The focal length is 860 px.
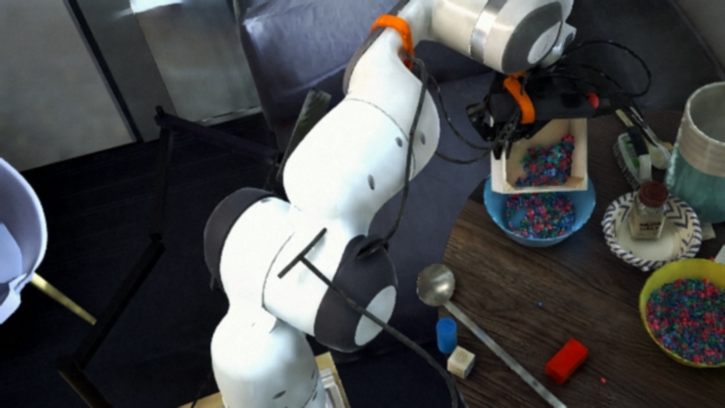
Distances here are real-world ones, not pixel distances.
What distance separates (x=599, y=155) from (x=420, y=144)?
28.07 inches

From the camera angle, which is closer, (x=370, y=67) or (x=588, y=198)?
(x=370, y=67)

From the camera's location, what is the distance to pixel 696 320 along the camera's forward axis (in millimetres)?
1272

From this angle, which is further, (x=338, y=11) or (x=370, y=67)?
(x=338, y=11)

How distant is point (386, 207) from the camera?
229.3 centimetres

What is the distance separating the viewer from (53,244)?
2.819 meters

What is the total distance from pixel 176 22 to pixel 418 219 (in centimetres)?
103.5

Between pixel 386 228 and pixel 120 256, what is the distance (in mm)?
983

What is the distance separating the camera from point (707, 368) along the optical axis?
124.6cm

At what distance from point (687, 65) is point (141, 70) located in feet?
5.413

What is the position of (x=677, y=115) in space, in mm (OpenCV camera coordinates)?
(561, -158, 1530)

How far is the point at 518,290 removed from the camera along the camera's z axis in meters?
1.355

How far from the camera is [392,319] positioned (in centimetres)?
227.5

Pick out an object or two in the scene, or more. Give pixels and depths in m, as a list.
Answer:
- scrub brush [637, 144]: 1.416 m
- blue bowl [491, 197]: 1.410 m
- small pale block [466, 360]: 1.261 m
- yellow bowl [714, 274]: 1.280 m
- open wooden box [556, 129]: 1.345 m

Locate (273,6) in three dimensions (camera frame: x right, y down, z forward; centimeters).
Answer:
(-24.0, -53.2, 231.9)

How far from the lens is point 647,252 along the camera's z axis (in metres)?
1.367

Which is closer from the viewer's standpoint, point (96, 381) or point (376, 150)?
point (376, 150)

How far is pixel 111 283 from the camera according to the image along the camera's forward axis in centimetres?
269.9
